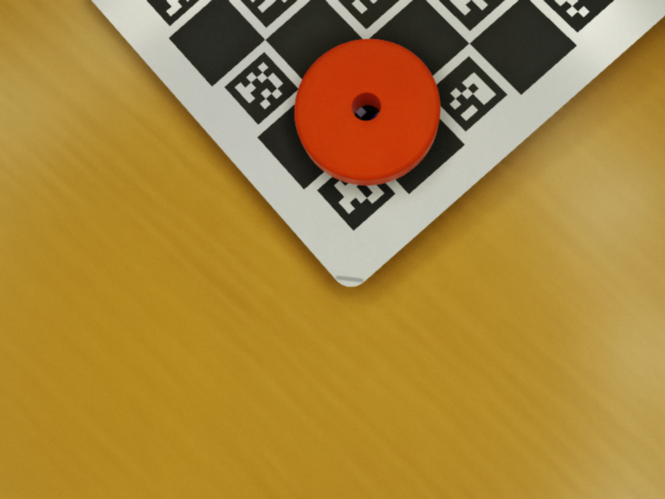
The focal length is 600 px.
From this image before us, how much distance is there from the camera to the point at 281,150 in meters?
0.165

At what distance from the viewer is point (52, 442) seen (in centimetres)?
16.3

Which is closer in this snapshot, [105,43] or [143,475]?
[143,475]

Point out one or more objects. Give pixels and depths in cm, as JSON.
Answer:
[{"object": "orange disc", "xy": [378, 139], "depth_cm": 15.3}]

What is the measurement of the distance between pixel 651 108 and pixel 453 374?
95mm

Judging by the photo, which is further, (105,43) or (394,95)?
(105,43)

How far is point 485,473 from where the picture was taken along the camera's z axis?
0.515 ft

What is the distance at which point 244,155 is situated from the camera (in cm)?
16.6

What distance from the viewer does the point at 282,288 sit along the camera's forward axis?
0.167 meters

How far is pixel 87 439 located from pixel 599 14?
0.179 metres

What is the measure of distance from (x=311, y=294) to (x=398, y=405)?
0.038m

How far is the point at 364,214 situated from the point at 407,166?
1.8 centimetres

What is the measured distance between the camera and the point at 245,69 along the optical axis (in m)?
0.169

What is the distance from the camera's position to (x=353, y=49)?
15.7 centimetres

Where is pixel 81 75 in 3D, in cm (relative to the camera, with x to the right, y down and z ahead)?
(-7.5, -5.2, 18.0)

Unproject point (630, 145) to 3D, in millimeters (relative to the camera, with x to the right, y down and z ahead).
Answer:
(84, -29, 170)

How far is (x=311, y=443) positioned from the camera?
0.525 feet

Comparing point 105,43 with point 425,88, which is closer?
point 425,88
